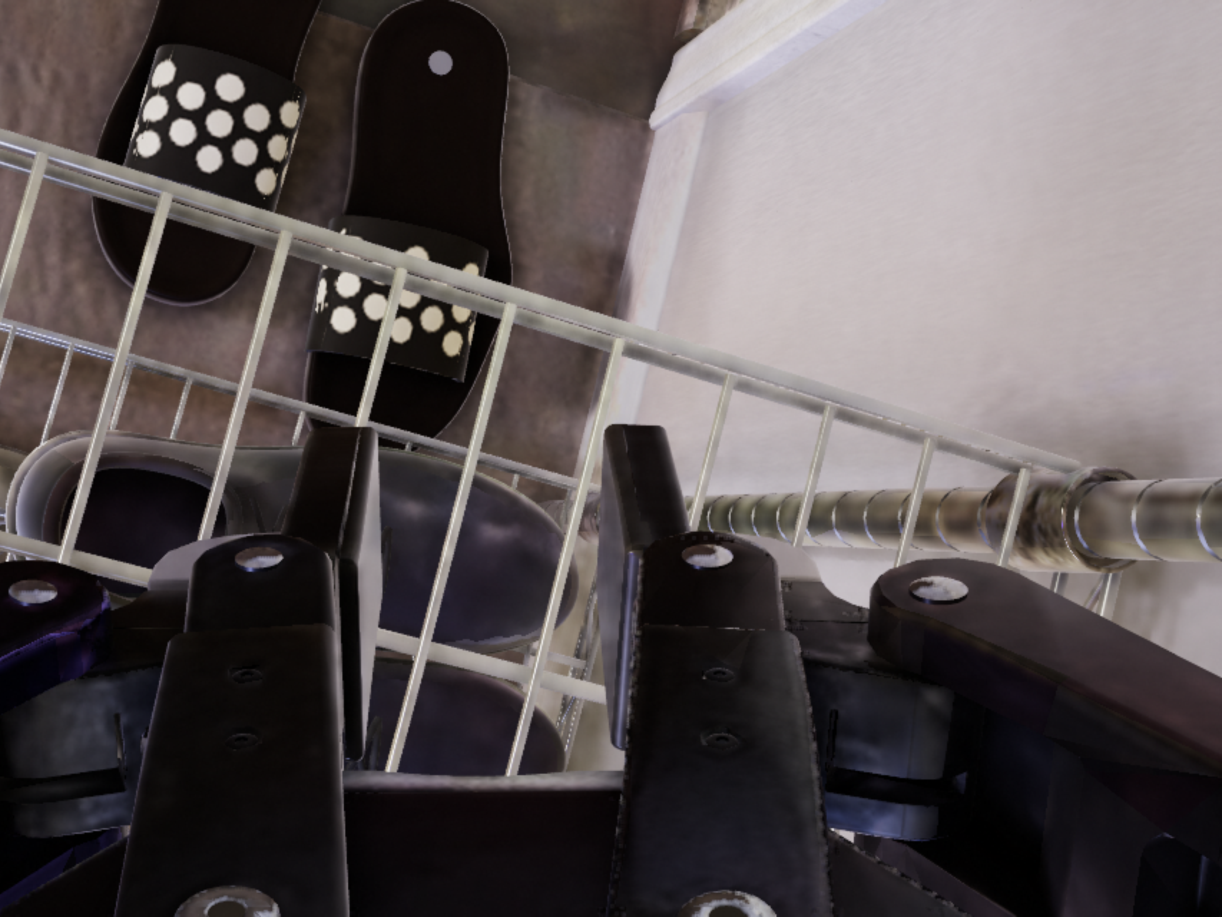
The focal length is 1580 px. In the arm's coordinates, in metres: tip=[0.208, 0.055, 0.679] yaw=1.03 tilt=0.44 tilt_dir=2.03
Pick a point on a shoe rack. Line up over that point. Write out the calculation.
Shoe rack: pixel (1055, 538)
Going straight down, the gripper lands at: (176, 509)
Error right in the picture ≈ 0.217 m
Error up in the picture ≈ -0.007 m
Picture right, in the arm's axes = (cos(yaw), sin(yaw)) = (cos(1.03), sin(1.03)) = (0.515, 0.857)
Picture up, in the arm's axes = (-sin(yaw), cos(yaw)) = (-0.857, 0.515)
Move = error right × picture right + error up × picture up = 0.217 × (0.515, 0.857) + (-0.007) × (-0.857, 0.515) = (0.118, 0.182) m
Goal = tip + move = (0.208, 0.055) + (0.118, 0.182) = (0.326, 0.237) m
Distance to move = √(0.118² + 0.182²) = 0.217 m
Already lined up (within 0.02 m)? 0.217 ≥ 0.02, so no
